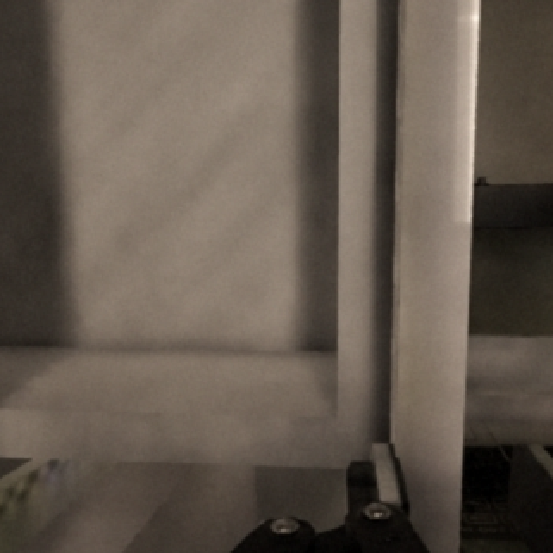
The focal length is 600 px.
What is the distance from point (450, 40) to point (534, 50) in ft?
3.087

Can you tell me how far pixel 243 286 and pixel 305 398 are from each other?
0.359 ft

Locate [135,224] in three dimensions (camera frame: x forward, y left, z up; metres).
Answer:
(0.308, 0.070, 0.025)

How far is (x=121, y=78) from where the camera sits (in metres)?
0.305

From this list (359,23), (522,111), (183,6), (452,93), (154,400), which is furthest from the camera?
(522,111)

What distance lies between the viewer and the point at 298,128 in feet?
0.962

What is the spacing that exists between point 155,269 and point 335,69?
129 mm

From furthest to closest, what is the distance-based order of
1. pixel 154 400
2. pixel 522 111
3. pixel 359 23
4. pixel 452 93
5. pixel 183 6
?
pixel 522 111, pixel 183 6, pixel 154 400, pixel 359 23, pixel 452 93

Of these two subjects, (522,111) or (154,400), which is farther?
(522,111)

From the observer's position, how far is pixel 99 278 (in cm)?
31.2

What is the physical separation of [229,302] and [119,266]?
59 millimetres

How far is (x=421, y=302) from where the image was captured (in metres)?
0.143

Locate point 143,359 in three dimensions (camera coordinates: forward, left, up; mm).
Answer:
(280, 61, -39)

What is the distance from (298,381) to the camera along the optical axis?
22.8cm

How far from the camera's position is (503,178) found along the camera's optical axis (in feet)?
3.171

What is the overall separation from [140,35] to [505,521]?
0.319 metres

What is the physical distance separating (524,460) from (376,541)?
0.060m

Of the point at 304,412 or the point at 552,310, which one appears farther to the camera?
the point at 552,310

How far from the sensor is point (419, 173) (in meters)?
0.142

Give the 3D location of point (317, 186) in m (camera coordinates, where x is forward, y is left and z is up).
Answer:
(0.293, -0.020, 0.042)

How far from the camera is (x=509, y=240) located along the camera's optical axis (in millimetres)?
969

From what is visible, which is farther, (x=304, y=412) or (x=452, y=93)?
(x=304, y=412)

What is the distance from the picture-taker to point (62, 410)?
19.0cm
